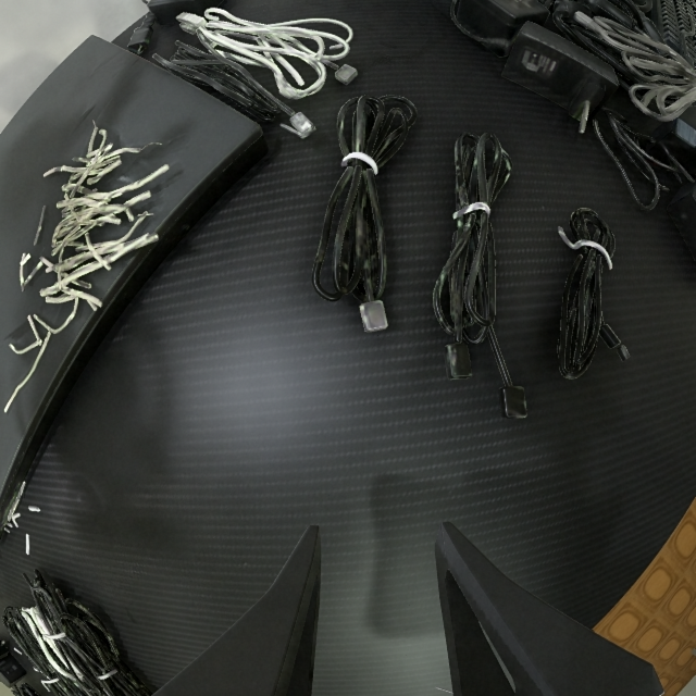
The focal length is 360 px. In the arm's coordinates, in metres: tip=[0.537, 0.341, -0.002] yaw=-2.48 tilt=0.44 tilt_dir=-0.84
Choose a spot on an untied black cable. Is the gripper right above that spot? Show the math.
Untied black cable: at (252, 99)
Spot straight below the gripper: (373, 482)
Error right in the image ~ -0.062 m
Error up in the image ~ 0.197 m
Image right, in the arm's axes = (cos(yaw), sin(yaw)) = (cos(-2.48), sin(-2.48)) = (-0.789, -0.614)
Image up, in the arm's axes = (-sin(yaw), cos(yaw)) = (0.614, -0.789)
Move = error right * image right + error up * image up = -0.062 * (-0.789, -0.614) + 0.197 * (0.614, -0.789) = (0.170, -0.117) m
Goal = tip + move = (0.537, 0.341) + (0.170, -0.117) = (0.707, 0.224) m
Length of the move = sqrt(0.170**2 + (-0.117)**2) = 0.206 m
Lined up (within 0.02 m)? 0.206 >= 0.02, so no
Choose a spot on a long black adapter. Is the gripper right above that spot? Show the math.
Long black adapter: at (535, 58)
Spot straight below the gripper: (373, 482)
Error right in the image ~ 0.101 m
Error up in the image ~ 0.233 m
Image right, in the arm's axes = (cos(yaw), sin(yaw)) = (cos(-2.48), sin(-2.48)) = (-0.789, -0.614)
Image up, in the arm's axes = (-sin(yaw), cos(yaw)) = (0.614, -0.789)
Move = error right * image right + error up * image up = 0.101 * (-0.789, -0.614) + 0.233 * (0.614, -0.789) = (0.063, -0.246) m
Goal = tip + move = (0.537, 0.341) + (0.063, -0.246) = (0.600, 0.095) m
Length of the move = sqrt(0.063**2 + (-0.246)**2) = 0.254 m
Lined up (within 0.02 m)? 0.254 >= 0.02, so no
